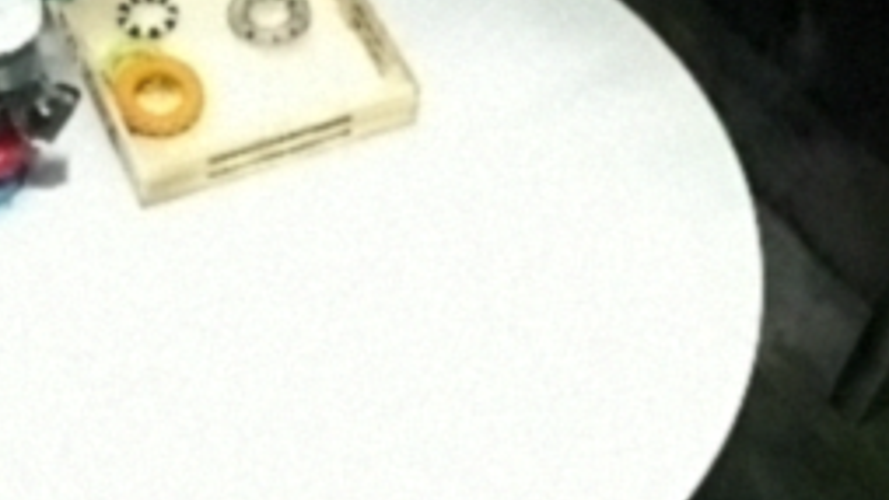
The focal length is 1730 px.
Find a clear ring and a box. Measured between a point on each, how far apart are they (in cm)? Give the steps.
Clear ring: pixel (288, 29), depth ≈ 170.3 cm
Box: pixel (309, 103), depth ≈ 167.7 cm
Difference in the image plane ≈ 7.7 cm
Depth difference = 170.3 - 167.7 = 2.6 cm
Straight-line distance = √(difference in the image plane² + depth difference²) = √(7.7² + 2.6²) = 8.1 cm
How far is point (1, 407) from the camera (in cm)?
148.5
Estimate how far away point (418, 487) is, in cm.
143.9
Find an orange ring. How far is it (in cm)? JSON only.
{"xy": [148, 120], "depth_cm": 163.3}
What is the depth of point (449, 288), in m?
1.554
